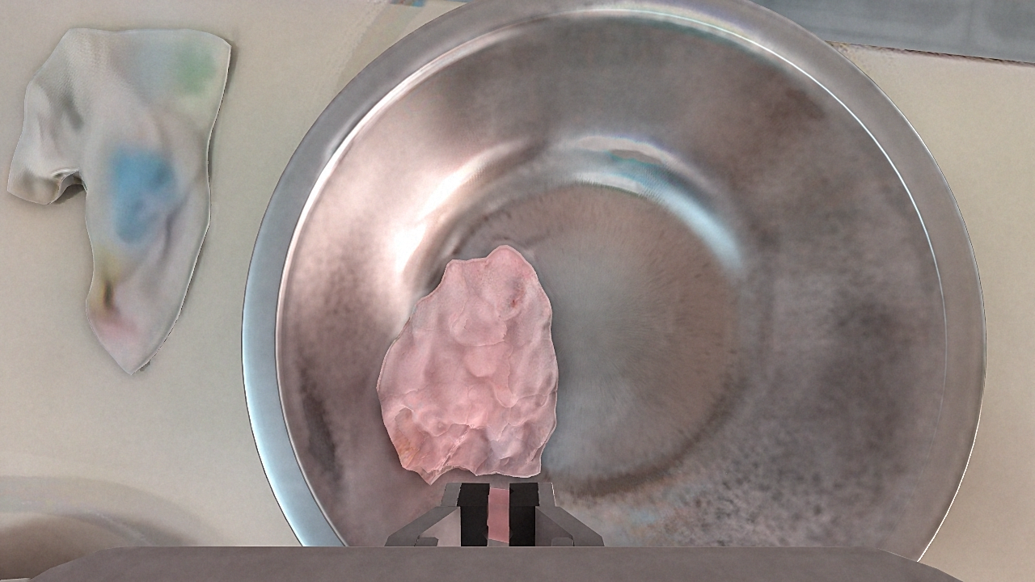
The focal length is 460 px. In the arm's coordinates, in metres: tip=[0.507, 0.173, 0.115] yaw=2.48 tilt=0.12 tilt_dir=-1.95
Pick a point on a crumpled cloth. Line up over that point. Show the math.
Crumpled cloth: pixel (104, 120)
Going straight down, the gripper lands at: (510, 434)
Error right in the image ≈ -0.222 m
Error up in the image ≈ 0.168 m
Image right, in the arm's axes = (cos(yaw), sin(yaw)) = (cos(2.48), sin(2.48)) = (-0.789, 0.614)
Image up, in the arm's axes = (-sin(yaw), cos(yaw)) = (-0.614, -0.789)
Move = error right × image right + error up × image up = -0.222 × (-0.789, 0.614) + 0.168 × (-0.614, -0.789) = (0.072, -0.269) m
Goal = tip + move = (0.507, 0.173) + (0.072, -0.269) = (0.579, -0.096) m
Length of the move = √(0.072² + (-0.269)²) = 0.278 m
Already lined up (within 0.02 m)? 0.278 ≥ 0.02, so no
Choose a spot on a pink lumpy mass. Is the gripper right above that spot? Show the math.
Pink lumpy mass: pixel (487, 321)
Going straight down, the gripper lands at: (510, 434)
Error right in the image ≈ -0.012 m
Error up in the image ≈ 0.059 m
Image right, in the arm's axes = (cos(yaw), sin(yaw)) = (cos(2.48), sin(2.48)) = (-0.789, 0.614)
Image up, in the arm's axes = (-sin(yaw), cos(yaw)) = (-0.614, -0.789)
Move = error right × image right + error up × image up = -0.012 × (-0.789, 0.614) + 0.059 × (-0.614, -0.789) = (-0.027, -0.054) m
Goal = tip + move = (0.507, 0.173) + (-0.027, -0.054) = (0.480, 0.119) m
Length of the move = √((-0.027)² + (-0.054)²) = 0.060 m
Lined up (within 0.02 m)? 0.060 ≥ 0.02, so no
